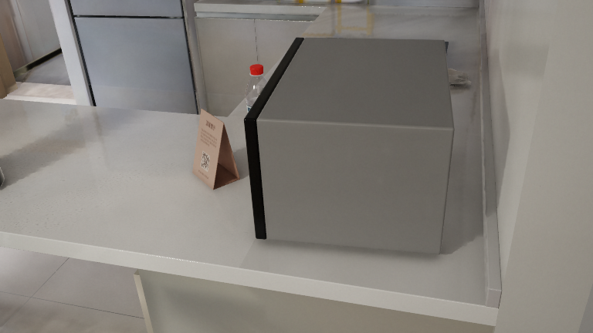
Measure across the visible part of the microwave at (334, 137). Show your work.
Actual size ≈ 33.8 cm
Endpoints: (244, 130), (452, 148)
Size in pixels = sqrt((452 - 244)^2 + (148 - 130)^2) = 209 px
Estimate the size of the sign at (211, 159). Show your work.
Actual size ≈ 16.1 cm
Endpoints: (200, 118), (219, 187)
Size in pixels = sqrt((219 - 200)^2 + (187 - 118)^2) = 72 px
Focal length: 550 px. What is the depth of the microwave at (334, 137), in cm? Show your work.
Distance = focal length * actual size / size in pixels = 550 * 33.8 / 209 = 88.9 cm
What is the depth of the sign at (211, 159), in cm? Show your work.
Distance = focal length * actual size / size in pixels = 550 * 16.1 / 72 = 123.0 cm
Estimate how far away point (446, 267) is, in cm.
96.7
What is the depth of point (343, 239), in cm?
100.3
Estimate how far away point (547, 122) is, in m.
0.709
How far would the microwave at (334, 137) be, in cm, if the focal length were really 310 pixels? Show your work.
Distance = focal length * actual size / size in pixels = 310 * 33.8 / 209 = 50.1 cm
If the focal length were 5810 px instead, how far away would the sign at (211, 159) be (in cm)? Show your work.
Distance = focal length * actual size / size in pixels = 5810 * 16.1 / 72 = 1299.2 cm
